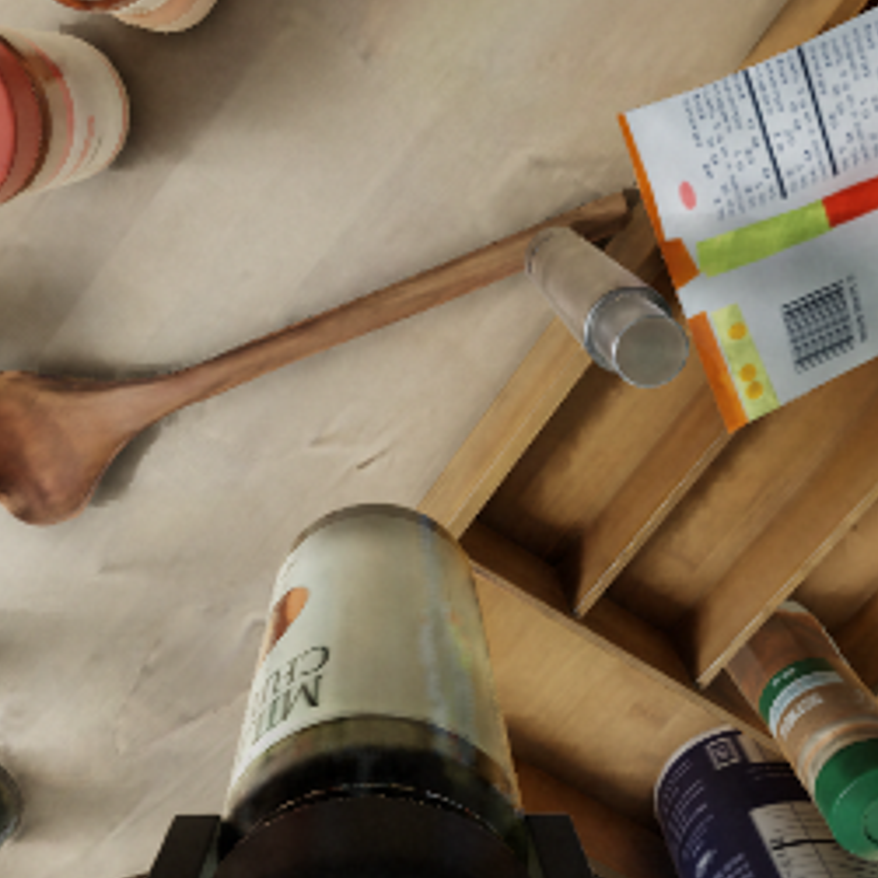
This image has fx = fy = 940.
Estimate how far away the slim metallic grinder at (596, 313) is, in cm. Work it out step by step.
Real span ≈ 2.3 cm
Edge pixels: (574, 337), (634, 276)
Span in pixels = √((634 − 574)² + (337 − 276)²) = 86 px
Distance = focal length × real span / span in pixels = 940 × 2.3 / 86 = 25.1 cm
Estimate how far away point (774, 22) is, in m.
0.349
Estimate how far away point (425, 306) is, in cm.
38.1
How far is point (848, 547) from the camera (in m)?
0.417
